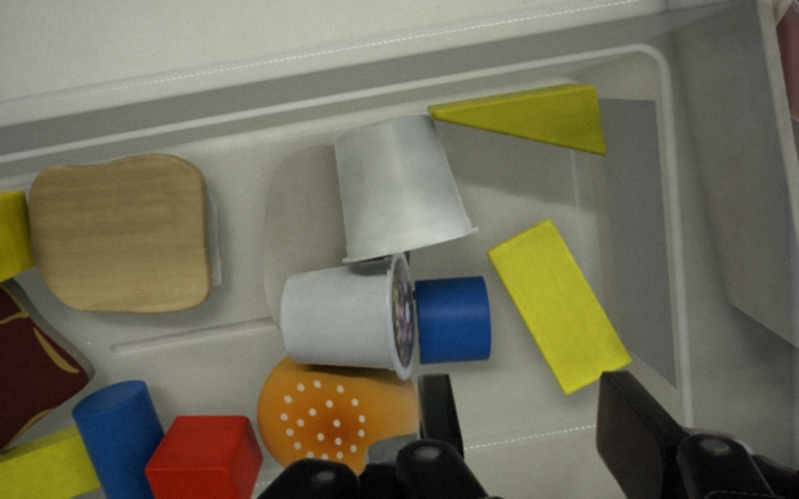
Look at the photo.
Input: Along the hand's own axes, what displacement gets it to the yellow toy block at (544, 287)?
Output: right: 0.031 m, up: 0.002 m, forward: 0.105 m
Input: Let me know if point (553, 240) or point (180, 265) is nearer to the fingertips.
Output: point (553, 240)
Input: How far do I shift left or right to line up with the short blue toy cylinder at (450, 324)?
Output: left: 0.007 m
